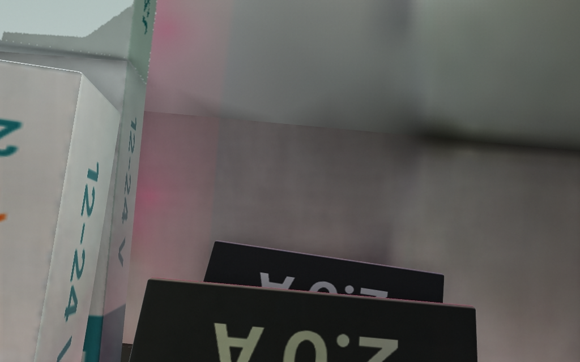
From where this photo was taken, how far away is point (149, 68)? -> Roughly 16.9cm from the viewpoint.
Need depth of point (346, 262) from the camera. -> I'd say 18.9cm.
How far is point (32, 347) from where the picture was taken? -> The depth is 9.6cm.
